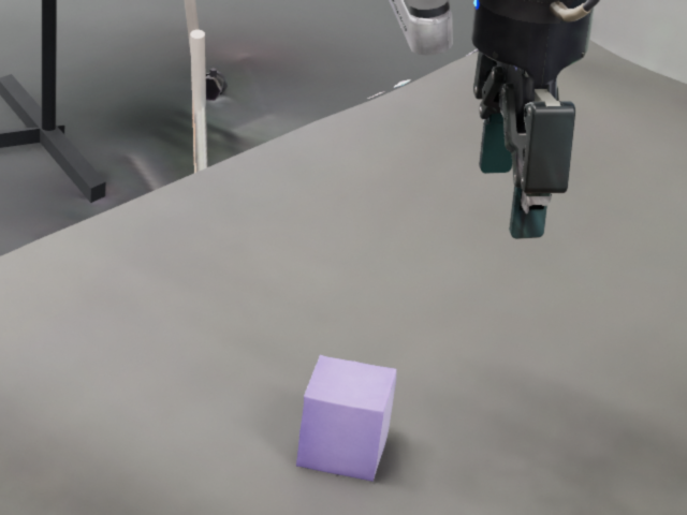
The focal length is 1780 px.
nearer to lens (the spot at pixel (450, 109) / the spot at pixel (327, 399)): the spot at pixel (327, 399)
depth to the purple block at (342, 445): 4.2 ft
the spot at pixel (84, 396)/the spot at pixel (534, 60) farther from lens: the spot at pixel (84, 396)
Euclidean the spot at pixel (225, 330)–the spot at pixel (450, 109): 1.7 ft
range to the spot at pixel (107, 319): 4.8 ft
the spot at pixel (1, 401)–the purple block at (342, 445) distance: 0.9 ft
